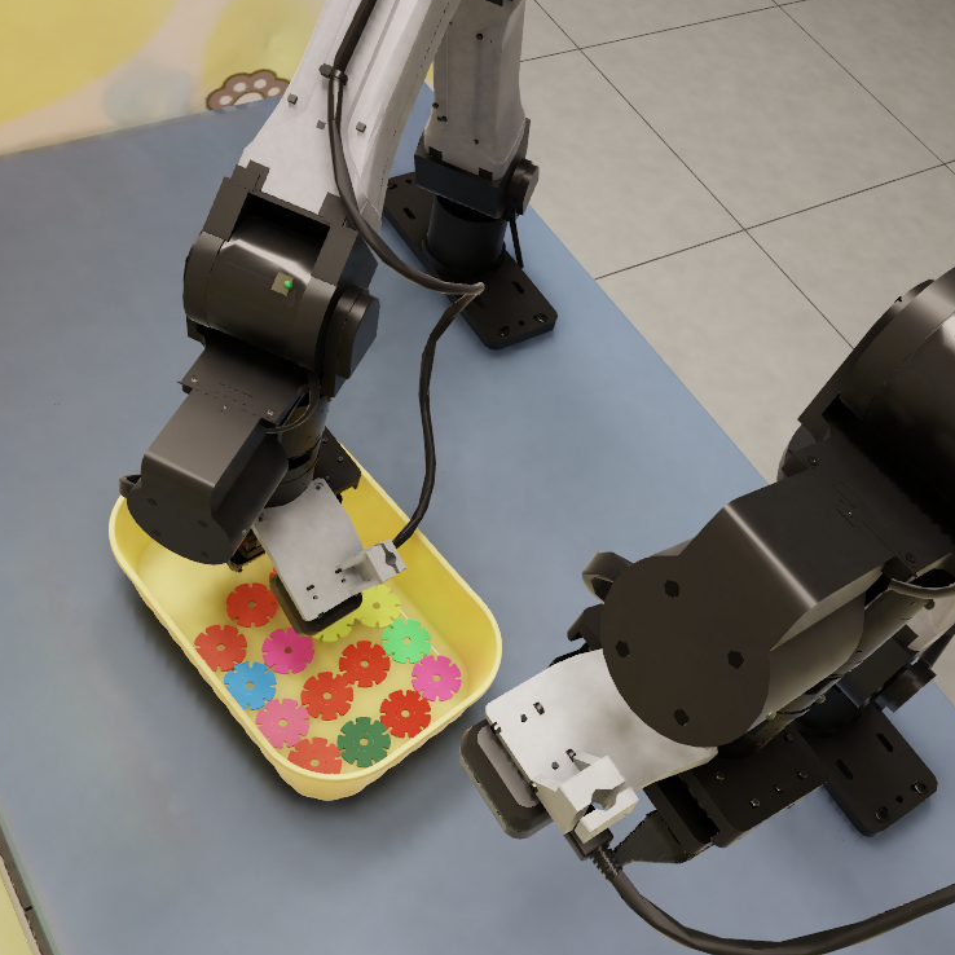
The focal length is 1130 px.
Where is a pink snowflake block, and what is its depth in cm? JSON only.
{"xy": [290, 714], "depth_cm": 70.5}
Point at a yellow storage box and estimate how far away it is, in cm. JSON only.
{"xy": [152, 567], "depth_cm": 74.4}
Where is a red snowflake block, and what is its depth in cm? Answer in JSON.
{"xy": [419, 720], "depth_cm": 72.1}
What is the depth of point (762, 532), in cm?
29.6
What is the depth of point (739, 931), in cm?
69.3
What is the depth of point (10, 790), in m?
0.652
